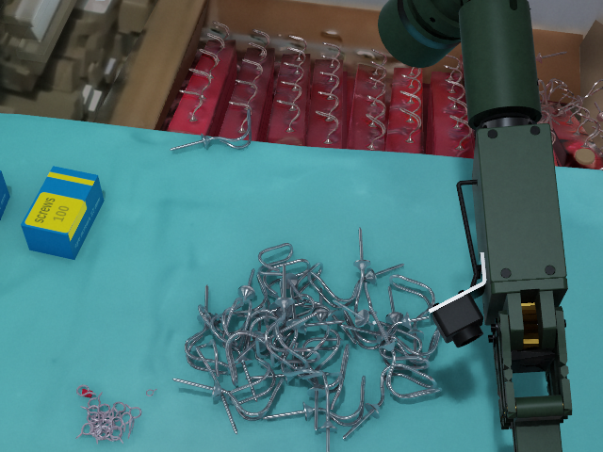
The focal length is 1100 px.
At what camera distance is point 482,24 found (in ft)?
2.139

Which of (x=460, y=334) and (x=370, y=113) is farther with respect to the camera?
(x=370, y=113)

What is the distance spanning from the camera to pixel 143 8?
1.775m

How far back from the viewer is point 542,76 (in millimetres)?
1509

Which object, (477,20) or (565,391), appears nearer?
(565,391)

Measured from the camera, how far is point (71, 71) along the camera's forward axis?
1606mm

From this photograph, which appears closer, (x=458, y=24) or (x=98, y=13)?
(x=458, y=24)

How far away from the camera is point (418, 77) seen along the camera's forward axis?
1.493 metres

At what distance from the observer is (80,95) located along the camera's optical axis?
63.68 inches

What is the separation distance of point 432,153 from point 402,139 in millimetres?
51

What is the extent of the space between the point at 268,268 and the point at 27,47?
2.652ft

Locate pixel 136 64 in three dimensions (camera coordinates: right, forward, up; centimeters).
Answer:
(-21.1, 141.1, 20.6)

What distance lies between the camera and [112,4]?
169.9 cm

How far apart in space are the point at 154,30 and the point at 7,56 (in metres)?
0.206

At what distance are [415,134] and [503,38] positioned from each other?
57.1 cm

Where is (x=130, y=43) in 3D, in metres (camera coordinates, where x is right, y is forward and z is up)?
(-0.271, 1.747, 0.289)

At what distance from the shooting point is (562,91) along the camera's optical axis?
1524mm
